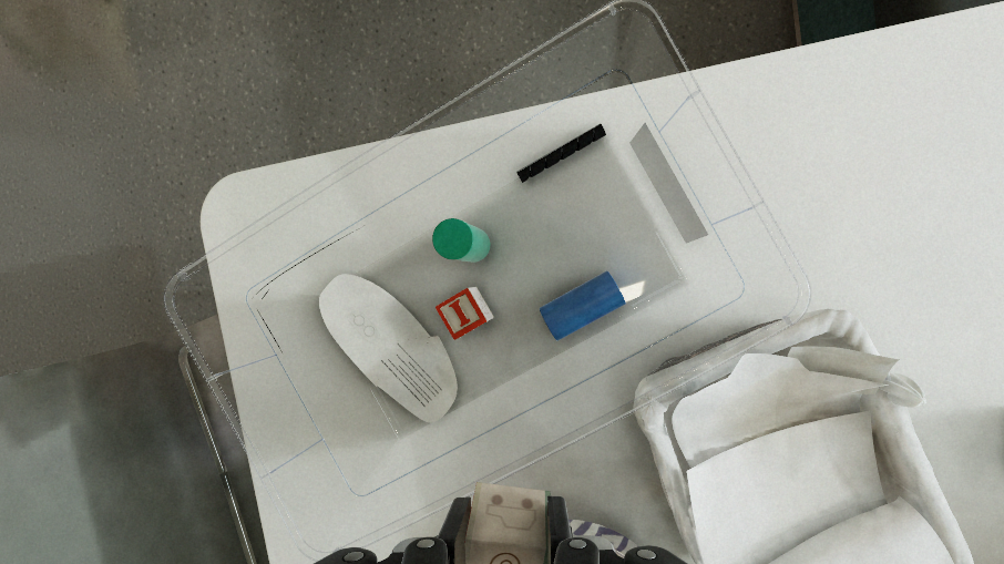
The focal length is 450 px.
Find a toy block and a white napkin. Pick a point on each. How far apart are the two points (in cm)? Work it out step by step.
Toy block: pixel (465, 308), depth ≈ 33.9 cm
White napkin: pixel (785, 386), depth ≈ 26.9 cm
Offset across the image ≈ 20.6 cm
Depth offset = 33.9 - 26.9 = 7.0 cm
Distance = sqrt(offset across the image^2 + depth offset^2) = sqrt(20.6^2 + 7.0^2) = 21.8 cm
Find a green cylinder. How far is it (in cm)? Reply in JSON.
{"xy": [453, 241], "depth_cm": 30.7}
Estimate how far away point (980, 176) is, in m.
0.333
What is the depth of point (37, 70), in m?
1.190
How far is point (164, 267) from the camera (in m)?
1.186
